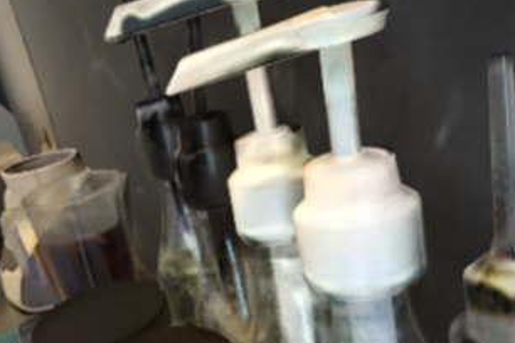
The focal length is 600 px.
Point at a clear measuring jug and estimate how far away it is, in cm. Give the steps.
Position in the image: (101, 251)
Edges: (11, 252), (132, 219)
Size in pixels = √((132 − 11)² + (252 − 219)²) = 125 px
True size ≈ 15.4 cm
Distance from the camera = focal length × true size ÷ size in pixels = 600 × 15.4 ÷ 125 = 73.9 cm
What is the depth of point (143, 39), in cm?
36.8
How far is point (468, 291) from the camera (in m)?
0.150
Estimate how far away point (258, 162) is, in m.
0.261
